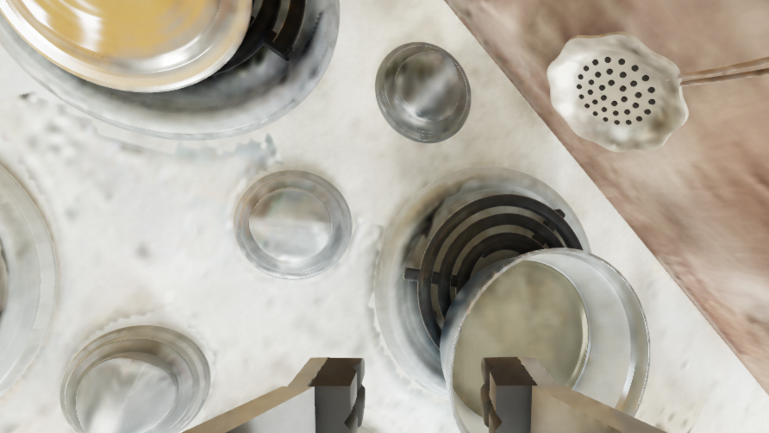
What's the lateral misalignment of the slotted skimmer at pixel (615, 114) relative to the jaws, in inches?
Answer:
About 3.0 in to the right.
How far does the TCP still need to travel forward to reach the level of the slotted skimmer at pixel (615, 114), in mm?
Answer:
Close to 33 mm.
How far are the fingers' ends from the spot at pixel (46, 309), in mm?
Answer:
Looks like 148 mm.
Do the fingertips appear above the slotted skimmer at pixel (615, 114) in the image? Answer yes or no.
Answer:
No.
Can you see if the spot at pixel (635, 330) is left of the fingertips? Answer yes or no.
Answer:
no
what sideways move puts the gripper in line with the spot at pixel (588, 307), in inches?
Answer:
Probably 3.4 in to the right.
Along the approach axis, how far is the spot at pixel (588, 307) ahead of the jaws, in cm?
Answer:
About 6.5 cm along the axis.
